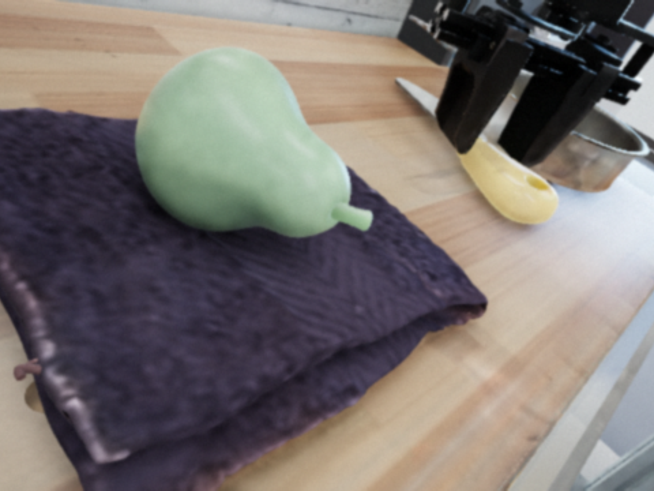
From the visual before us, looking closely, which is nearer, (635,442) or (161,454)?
(161,454)

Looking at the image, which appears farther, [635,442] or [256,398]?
[635,442]

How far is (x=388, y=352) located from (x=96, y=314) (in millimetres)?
64

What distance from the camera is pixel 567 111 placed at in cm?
20.6

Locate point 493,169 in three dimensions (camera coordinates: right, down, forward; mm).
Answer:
(69, -31, 208)

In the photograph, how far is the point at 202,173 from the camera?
0.101 metres

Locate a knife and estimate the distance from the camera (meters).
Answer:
(502, 190), 0.201 meters

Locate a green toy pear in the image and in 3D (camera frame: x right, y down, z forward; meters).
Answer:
(205, 123), at (-0.024, -0.024, 0.097)

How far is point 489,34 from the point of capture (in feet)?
0.610

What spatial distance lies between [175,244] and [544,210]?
14.7 cm

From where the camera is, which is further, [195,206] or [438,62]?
[438,62]

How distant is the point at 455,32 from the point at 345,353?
0.134 metres

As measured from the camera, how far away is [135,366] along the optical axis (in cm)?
8.5

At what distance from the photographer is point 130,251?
0.342 ft

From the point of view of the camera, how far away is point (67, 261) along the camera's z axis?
0.097 metres

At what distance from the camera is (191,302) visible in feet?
0.329

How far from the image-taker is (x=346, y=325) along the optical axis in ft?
0.368

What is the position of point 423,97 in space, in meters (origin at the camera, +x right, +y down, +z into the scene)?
(0.053, -0.082, 0.280)
